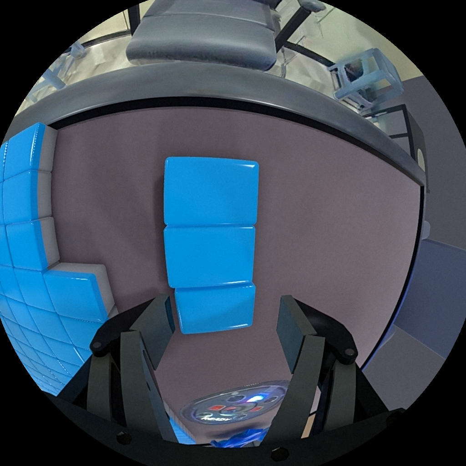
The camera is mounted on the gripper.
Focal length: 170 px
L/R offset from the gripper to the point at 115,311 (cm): left: 9.1
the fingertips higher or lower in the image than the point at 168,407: higher
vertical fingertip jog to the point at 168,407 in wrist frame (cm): down: 22.7
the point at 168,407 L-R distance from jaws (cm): left: 9.5
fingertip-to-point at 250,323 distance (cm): 2.8
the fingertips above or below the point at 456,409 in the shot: above
